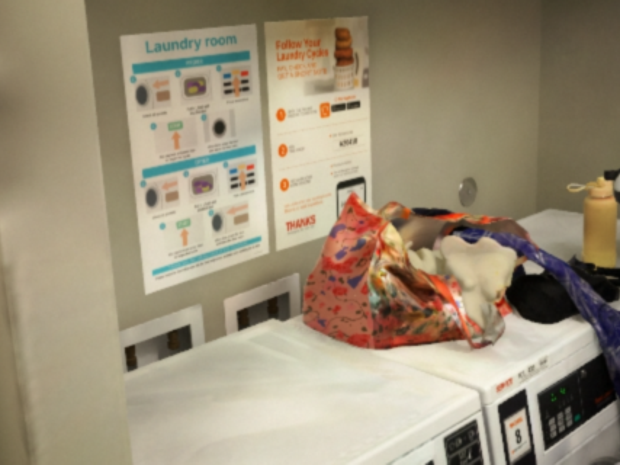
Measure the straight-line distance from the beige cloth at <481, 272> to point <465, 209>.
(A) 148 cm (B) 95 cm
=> B
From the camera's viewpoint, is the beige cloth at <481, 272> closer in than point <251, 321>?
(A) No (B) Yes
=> B
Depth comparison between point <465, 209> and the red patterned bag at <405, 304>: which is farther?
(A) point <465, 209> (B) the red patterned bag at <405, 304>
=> A
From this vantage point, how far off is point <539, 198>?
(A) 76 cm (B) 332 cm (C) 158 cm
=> B
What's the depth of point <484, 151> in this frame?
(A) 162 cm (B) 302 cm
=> B
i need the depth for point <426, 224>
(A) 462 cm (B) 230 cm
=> B
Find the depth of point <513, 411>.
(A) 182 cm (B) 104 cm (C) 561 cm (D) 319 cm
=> A
